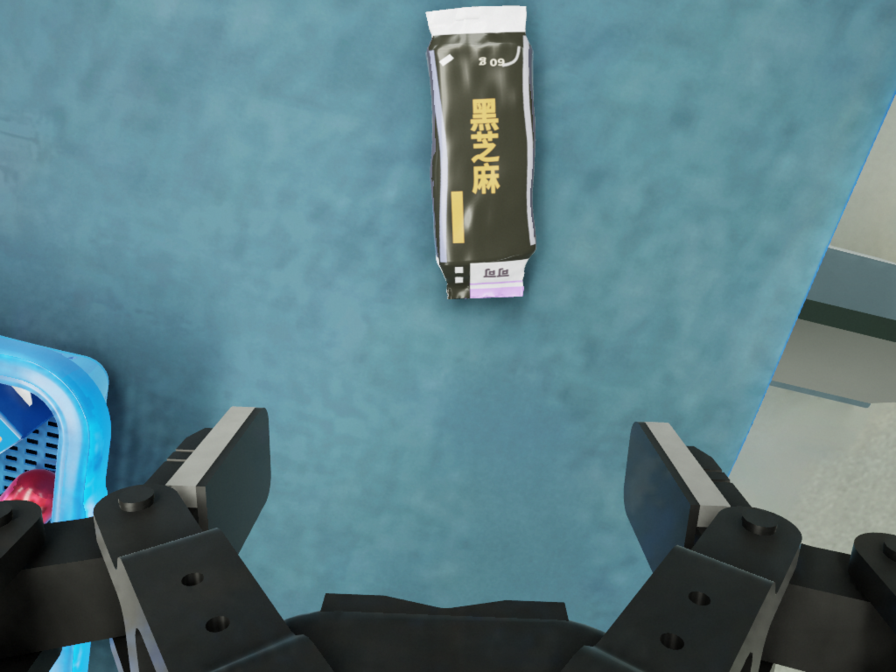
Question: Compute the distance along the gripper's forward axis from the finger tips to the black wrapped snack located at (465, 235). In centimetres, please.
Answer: Around 20.7 centimetres

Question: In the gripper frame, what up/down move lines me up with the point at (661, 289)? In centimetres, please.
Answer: Down: 1.9 centimetres

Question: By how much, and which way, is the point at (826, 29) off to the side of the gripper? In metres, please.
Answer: Right: 0.195 metres

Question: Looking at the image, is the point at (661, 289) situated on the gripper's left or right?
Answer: Right

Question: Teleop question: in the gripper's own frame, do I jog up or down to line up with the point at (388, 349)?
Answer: Down

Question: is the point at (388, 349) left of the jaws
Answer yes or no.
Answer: Yes

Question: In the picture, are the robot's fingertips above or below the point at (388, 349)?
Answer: Below

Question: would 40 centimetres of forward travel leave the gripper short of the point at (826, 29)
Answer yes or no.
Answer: No

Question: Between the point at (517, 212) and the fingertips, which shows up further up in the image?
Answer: The point at (517, 212)

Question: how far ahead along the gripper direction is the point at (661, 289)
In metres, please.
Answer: Around 0.249 metres

